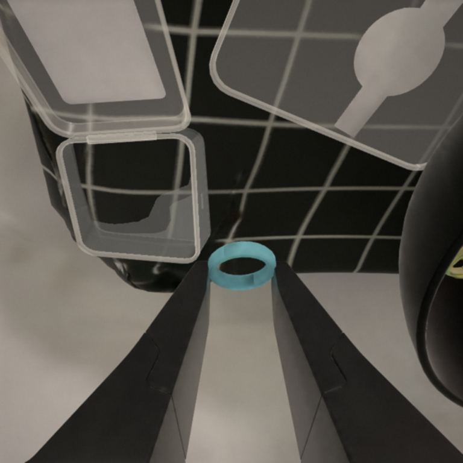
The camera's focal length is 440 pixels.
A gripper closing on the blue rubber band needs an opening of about 0.019 meters.
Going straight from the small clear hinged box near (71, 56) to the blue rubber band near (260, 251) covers 0.086 meters.
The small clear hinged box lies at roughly 0.139 meters from the camera.
